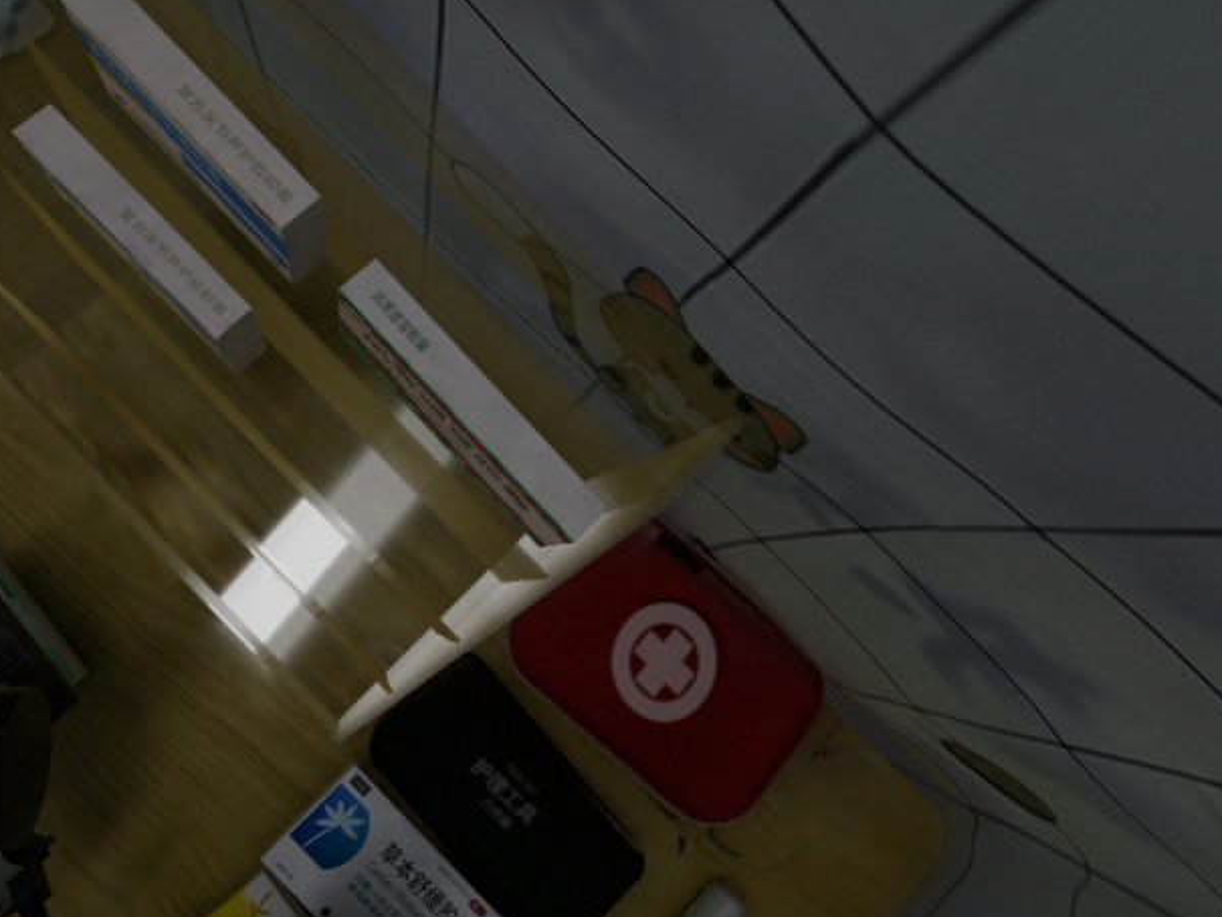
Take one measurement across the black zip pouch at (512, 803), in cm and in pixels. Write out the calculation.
Physical size: about 8.7 cm
Opposite edges: (452, 855), (567, 758)
Apparent size = sqrt((567 - 452)^2 + (855 - 758)^2) = 150 px
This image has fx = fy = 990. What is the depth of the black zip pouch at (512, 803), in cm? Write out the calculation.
Distance from the camera = focal length * physical size / apparent size = 990 * 8.7 / 150 = 57.4 cm
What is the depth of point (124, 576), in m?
0.611
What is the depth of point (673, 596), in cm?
61.4
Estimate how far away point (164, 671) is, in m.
0.608
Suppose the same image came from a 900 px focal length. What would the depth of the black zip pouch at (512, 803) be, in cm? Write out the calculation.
Distance from the camera = focal length * physical size / apparent size = 900 * 8.7 / 150 = 52.2 cm
